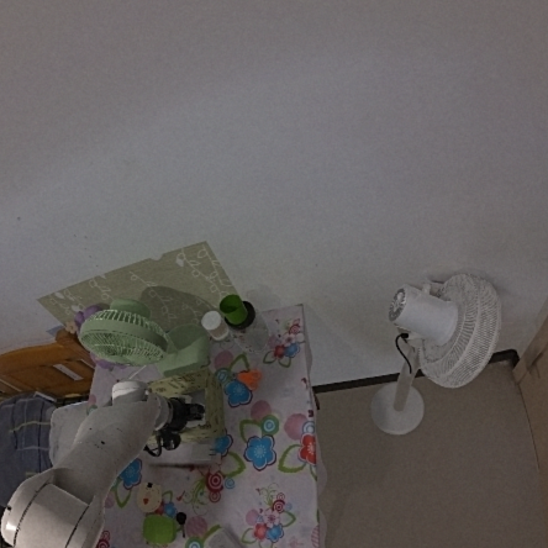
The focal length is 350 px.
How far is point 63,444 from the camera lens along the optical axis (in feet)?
3.524

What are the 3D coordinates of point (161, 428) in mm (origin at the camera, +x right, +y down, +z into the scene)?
(-232, 313, 631)

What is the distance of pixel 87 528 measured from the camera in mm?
258

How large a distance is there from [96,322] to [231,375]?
0.380 metres

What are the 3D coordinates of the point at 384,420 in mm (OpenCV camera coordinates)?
(479, 595, 1316)

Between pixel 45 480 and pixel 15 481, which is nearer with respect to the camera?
pixel 45 480

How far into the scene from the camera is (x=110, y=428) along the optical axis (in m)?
0.427

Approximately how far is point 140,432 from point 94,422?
3.01 inches

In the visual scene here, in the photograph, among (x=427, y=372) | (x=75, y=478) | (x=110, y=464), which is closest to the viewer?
(x=75, y=478)

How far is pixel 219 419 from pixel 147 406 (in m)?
0.284

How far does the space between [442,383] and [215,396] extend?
1.862 feet

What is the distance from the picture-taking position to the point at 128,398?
1.815ft

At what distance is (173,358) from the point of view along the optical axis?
0.928 meters

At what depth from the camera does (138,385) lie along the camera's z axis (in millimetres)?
577

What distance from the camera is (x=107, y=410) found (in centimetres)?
48.1

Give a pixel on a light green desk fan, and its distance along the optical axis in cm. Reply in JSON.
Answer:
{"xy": [186, 348], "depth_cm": 94.3}

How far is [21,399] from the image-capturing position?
133.8cm

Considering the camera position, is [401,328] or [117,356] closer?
[117,356]
